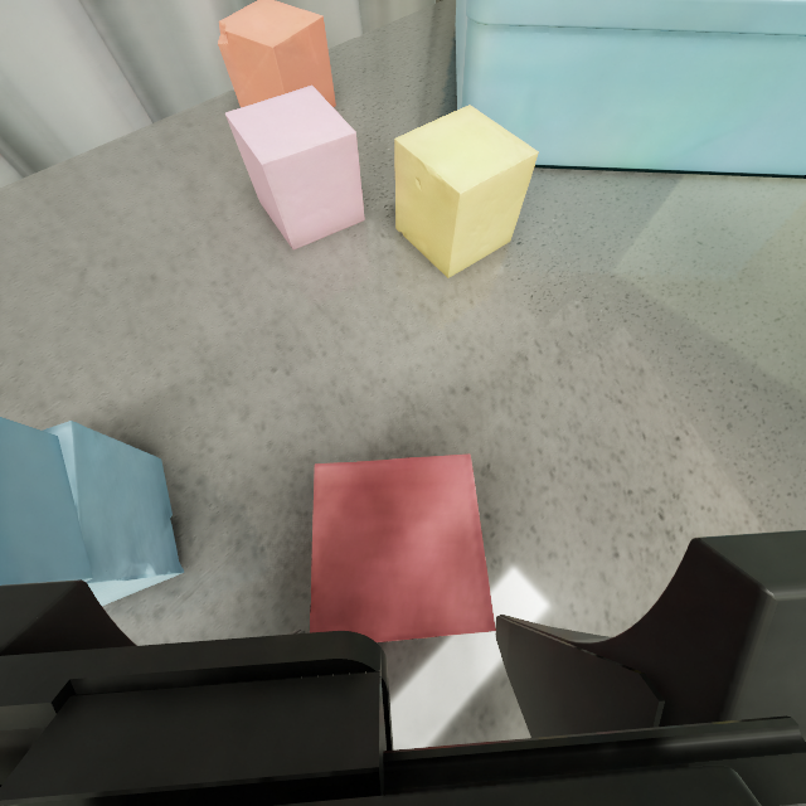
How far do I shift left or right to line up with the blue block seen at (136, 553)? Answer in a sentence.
For the fingers to line up with the blue block seen at (136, 553), the hand should shift 10.8 centimeters left.
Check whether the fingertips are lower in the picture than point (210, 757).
No.
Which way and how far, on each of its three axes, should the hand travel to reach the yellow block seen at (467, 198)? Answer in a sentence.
The displacement from the fingertips to the yellow block seen at (467, 198) in the end-effector frame is 4.1 centimeters right, 17.6 centimeters up and 11.2 centimeters forward.
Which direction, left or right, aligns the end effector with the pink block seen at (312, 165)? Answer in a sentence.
The pink block seen at (312, 165) lies to the gripper's left.
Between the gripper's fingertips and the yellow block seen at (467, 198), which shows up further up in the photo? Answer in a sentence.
In the photo, the yellow block seen at (467, 198) appears further up.
